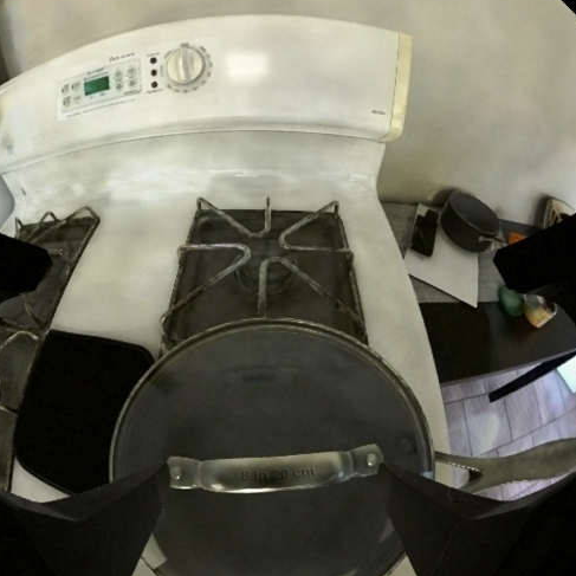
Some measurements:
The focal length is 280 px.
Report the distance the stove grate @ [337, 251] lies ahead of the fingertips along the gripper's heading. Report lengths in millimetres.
219
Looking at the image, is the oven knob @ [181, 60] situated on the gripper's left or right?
left
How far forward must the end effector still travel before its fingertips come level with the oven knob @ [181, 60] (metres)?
0.140
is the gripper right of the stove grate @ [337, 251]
No.
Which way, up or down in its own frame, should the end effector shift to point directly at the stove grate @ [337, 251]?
up
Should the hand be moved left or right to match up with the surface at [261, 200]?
left
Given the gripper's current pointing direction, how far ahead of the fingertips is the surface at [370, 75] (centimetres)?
16.9
